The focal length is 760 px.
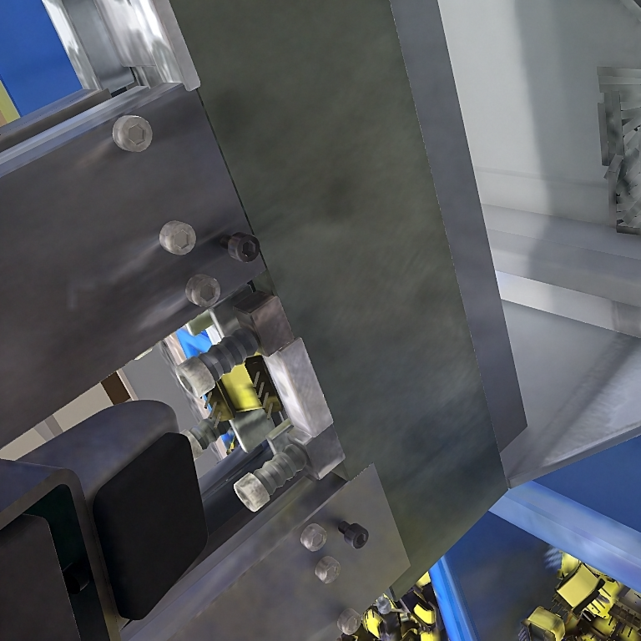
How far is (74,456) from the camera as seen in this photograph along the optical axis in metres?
0.114

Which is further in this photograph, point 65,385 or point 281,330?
point 281,330

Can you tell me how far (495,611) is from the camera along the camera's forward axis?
41.5 cm

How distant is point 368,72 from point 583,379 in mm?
167

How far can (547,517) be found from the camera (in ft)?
0.944

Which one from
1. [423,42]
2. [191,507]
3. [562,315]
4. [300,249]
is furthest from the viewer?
[562,315]

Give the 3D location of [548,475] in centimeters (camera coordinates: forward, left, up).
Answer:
(33.1, -9.9, -6.7)

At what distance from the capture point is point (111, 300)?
15.8 cm

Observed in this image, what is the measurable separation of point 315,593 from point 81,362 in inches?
4.11

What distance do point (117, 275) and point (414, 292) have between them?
0.291ft

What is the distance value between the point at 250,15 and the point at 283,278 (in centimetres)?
5.9

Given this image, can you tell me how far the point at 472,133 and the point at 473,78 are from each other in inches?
0.97

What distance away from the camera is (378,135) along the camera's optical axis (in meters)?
0.192

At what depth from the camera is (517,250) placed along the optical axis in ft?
1.047

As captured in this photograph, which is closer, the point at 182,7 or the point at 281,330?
the point at 182,7

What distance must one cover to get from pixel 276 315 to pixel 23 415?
0.204 ft

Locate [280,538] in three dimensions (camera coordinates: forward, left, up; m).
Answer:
(0.206, 0.011, -0.059)

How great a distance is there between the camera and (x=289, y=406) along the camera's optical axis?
8.00 inches

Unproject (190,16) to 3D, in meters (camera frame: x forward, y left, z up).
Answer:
(0.153, 0.026, 0.061)

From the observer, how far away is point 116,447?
0.115 meters

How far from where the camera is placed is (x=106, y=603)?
0.356 ft

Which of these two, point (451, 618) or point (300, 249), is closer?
point (300, 249)

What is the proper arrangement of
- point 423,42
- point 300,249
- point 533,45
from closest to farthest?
1. point 300,249
2. point 423,42
3. point 533,45
